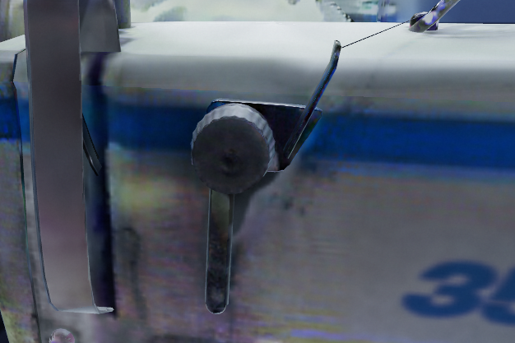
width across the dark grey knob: 2 cm.
